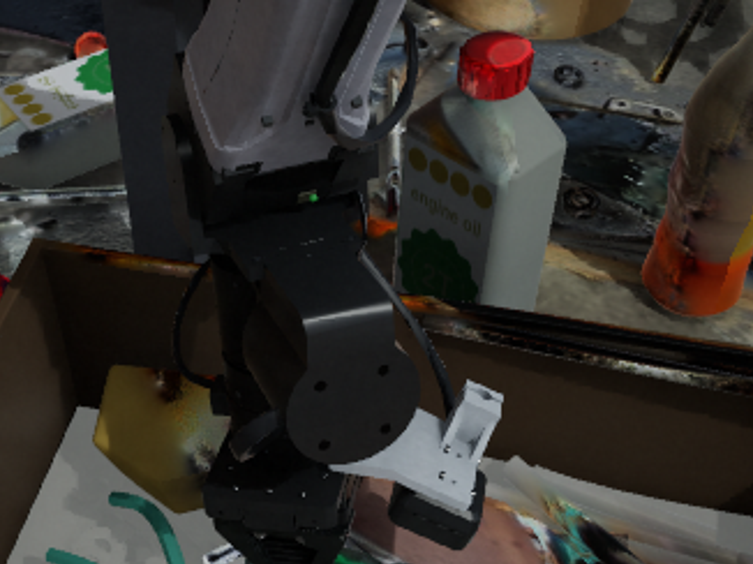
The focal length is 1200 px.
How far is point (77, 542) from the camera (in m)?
0.70
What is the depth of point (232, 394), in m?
0.56
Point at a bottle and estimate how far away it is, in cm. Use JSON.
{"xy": [703, 241], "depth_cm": 80.3}
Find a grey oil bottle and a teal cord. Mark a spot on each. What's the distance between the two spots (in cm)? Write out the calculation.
Grey oil bottle: pixel (509, 149), depth ≈ 69.0 cm
Teal cord: pixel (118, 498), depth ≈ 66.1 cm
Difference in the image plane ≈ 29.5 cm
Depth difference = 69.0 - 66.1 = 2.9 cm
Straight-line distance = √(difference in the image plane² + depth difference²) = √(29.5² + 2.9²) = 29.6 cm
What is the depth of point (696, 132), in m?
0.75
